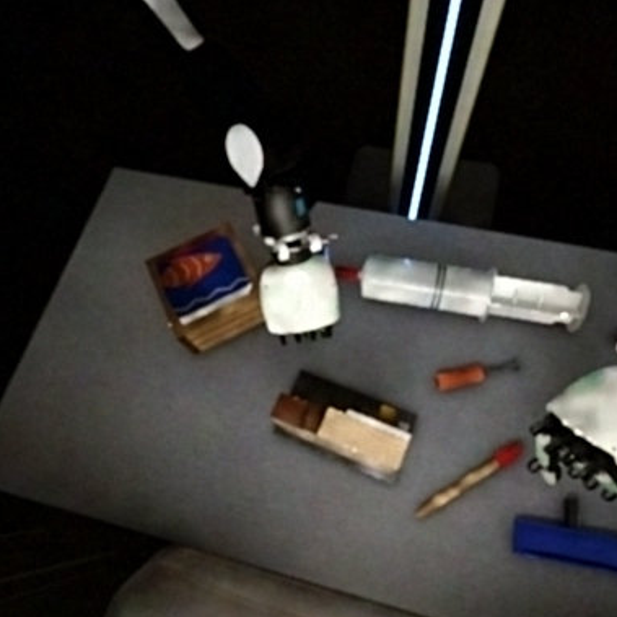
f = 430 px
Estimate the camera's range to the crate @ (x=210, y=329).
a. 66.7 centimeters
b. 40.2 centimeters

a

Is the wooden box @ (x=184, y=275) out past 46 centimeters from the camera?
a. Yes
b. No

a

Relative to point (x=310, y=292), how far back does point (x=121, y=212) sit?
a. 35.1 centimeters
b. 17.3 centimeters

a

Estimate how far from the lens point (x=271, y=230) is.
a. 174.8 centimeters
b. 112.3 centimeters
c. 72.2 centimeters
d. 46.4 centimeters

d

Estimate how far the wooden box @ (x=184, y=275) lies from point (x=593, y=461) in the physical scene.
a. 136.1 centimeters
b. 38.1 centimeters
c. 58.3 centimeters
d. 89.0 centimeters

c

